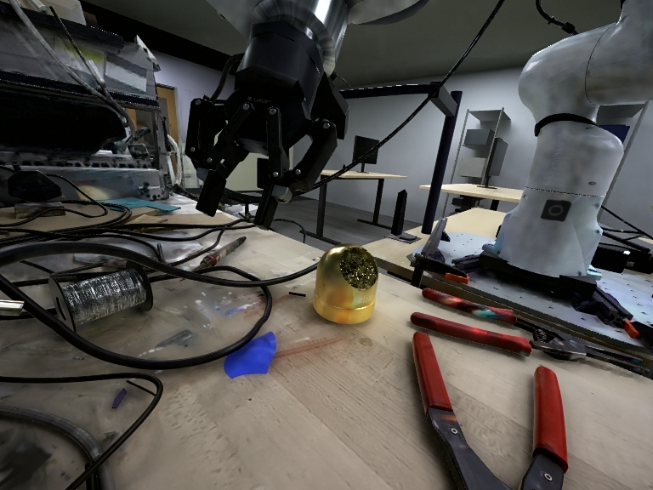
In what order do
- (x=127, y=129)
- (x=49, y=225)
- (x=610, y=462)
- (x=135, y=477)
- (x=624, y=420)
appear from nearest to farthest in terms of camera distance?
1. (x=135, y=477)
2. (x=610, y=462)
3. (x=624, y=420)
4. (x=49, y=225)
5. (x=127, y=129)

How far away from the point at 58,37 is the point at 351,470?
34.83 inches

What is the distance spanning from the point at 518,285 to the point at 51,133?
999 millimetres

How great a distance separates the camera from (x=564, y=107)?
0.42m

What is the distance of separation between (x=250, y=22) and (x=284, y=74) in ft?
0.25

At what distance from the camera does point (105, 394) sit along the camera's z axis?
166mm

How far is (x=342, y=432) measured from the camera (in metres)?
0.15

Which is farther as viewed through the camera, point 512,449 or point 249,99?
point 249,99

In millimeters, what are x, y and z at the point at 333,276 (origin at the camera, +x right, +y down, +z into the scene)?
(7, 30, 246)

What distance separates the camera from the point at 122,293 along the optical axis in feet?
0.72

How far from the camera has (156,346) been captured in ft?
0.68

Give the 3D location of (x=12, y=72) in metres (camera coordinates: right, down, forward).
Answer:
(-0.594, -0.325, 0.486)

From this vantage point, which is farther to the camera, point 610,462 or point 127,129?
point 127,129

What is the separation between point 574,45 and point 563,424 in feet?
1.78

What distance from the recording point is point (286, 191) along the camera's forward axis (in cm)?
21.9

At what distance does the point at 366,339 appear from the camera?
0.782 ft

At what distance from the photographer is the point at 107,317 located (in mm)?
237
